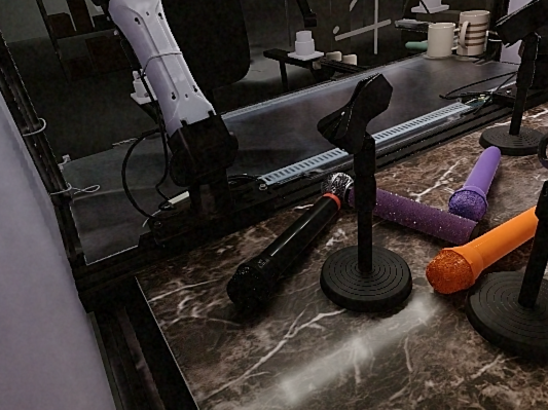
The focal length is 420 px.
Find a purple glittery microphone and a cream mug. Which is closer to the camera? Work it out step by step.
Purple glittery microphone: pixel (400, 209), depth ≈ 59.0 cm
Cream mug: pixel (445, 39), depth ≈ 128.8 cm
Depths: 59.0 < 128.8
Closer: purple glittery microphone
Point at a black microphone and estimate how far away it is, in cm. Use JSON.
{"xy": [267, 264], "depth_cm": 50.8}
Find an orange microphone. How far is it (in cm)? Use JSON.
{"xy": [455, 262], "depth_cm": 46.7}
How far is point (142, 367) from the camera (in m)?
0.502
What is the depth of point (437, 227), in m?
0.558
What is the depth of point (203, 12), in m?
1.935
